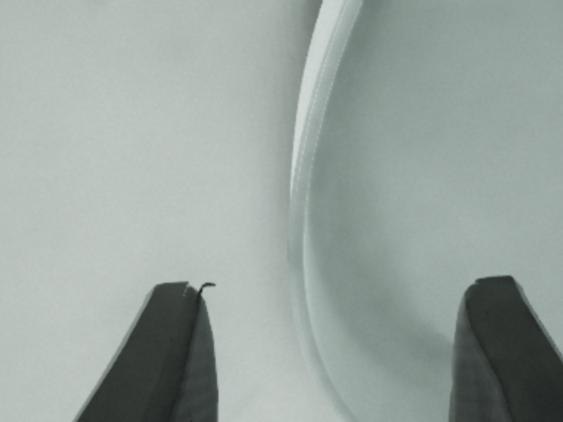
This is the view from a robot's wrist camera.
- camera-nearest of the spot at [18, 69] and the spot at [513, 32]: The spot at [18, 69]
- range the spot at [60, 378] to the spot at [411, 416]: 6.6cm
- depth of the spot at [201, 255]: 13.8cm
